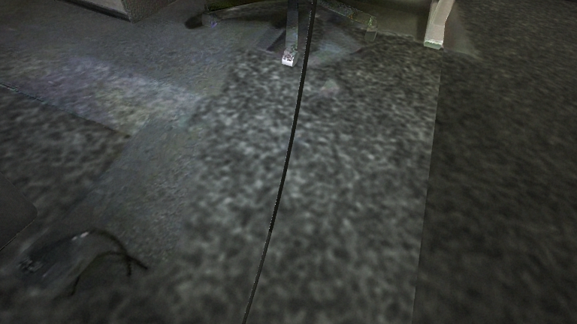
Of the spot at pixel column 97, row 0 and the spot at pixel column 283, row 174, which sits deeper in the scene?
the spot at pixel column 97, row 0
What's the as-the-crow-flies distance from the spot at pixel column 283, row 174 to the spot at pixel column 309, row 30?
15.0 centimeters
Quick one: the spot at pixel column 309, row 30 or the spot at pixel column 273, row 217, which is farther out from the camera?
the spot at pixel column 273, row 217
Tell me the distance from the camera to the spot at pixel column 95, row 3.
105.5 centimeters
